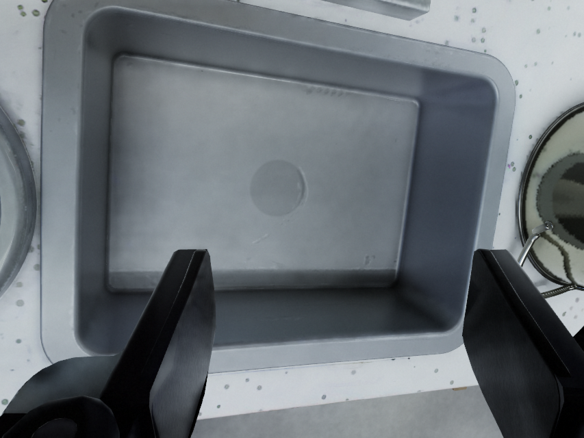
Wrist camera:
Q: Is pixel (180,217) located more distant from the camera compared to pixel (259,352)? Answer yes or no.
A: Yes.
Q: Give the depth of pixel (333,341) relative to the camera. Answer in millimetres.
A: 274 mm.
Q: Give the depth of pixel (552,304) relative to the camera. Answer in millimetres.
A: 331 mm.
